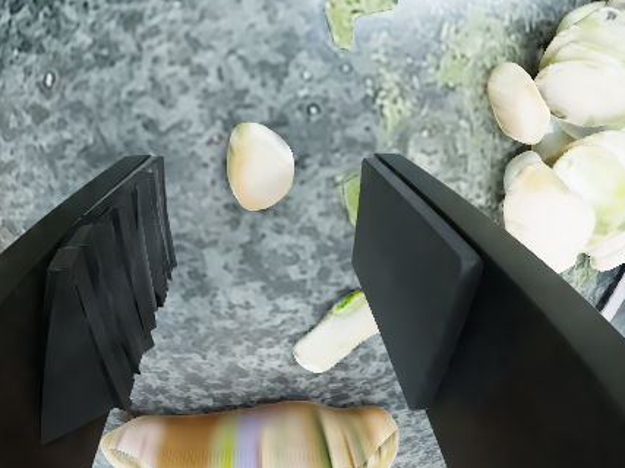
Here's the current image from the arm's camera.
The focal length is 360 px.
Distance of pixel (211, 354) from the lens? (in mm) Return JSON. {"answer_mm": 152}
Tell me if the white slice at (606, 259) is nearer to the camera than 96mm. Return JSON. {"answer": false}
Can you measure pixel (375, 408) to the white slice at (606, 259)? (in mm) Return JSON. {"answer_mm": 145}
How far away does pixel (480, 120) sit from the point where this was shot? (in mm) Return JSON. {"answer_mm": 121}
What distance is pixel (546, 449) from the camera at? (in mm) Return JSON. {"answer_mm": 24}
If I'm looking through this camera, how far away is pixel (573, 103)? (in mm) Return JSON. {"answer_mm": 106}
